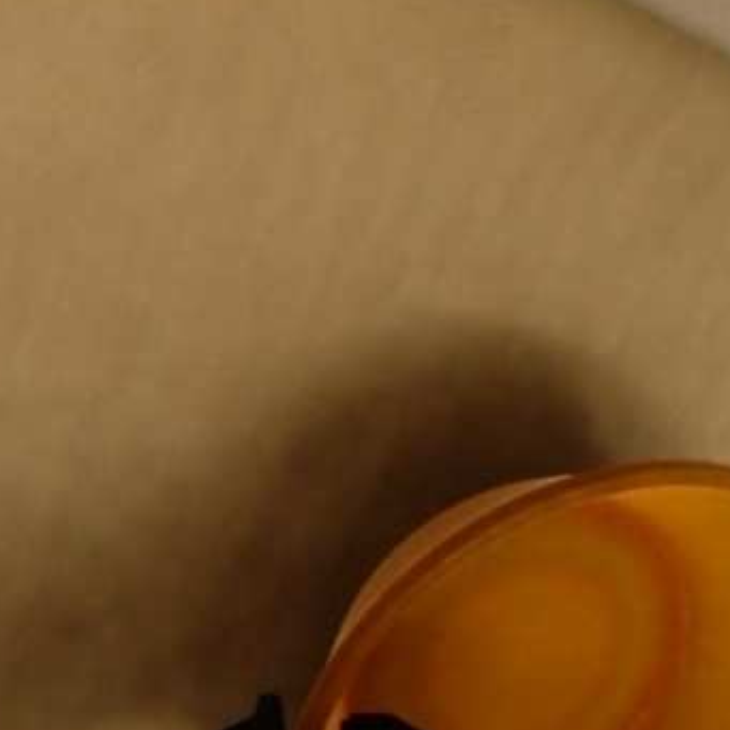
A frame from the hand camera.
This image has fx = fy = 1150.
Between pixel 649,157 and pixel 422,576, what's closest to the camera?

It looks like pixel 422,576 is nearer.

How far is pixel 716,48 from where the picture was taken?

Roughly 16.0 cm.

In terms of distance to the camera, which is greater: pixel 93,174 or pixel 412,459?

Pixel 412,459 is further.

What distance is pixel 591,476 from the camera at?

About 12.1 cm from the camera.

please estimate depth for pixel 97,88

Depth: 12.2 cm.

